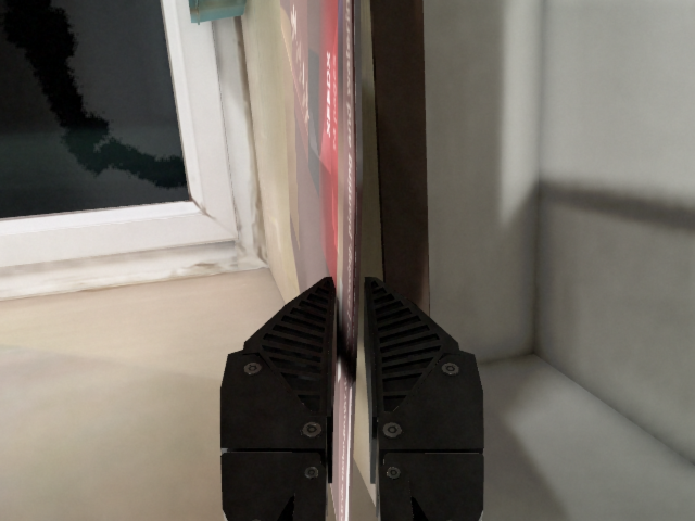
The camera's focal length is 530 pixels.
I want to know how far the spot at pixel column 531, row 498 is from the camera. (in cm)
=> 25.3 cm
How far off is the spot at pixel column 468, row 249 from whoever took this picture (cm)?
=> 36.3 cm
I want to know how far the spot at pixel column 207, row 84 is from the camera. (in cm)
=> 72.8 cm
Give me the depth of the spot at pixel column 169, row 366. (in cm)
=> 50.5 cm
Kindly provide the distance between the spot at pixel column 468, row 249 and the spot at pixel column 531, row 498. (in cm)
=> 16.3 cm
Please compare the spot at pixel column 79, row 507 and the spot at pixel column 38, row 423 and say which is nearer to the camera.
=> The spot at pixel column 79, row 507
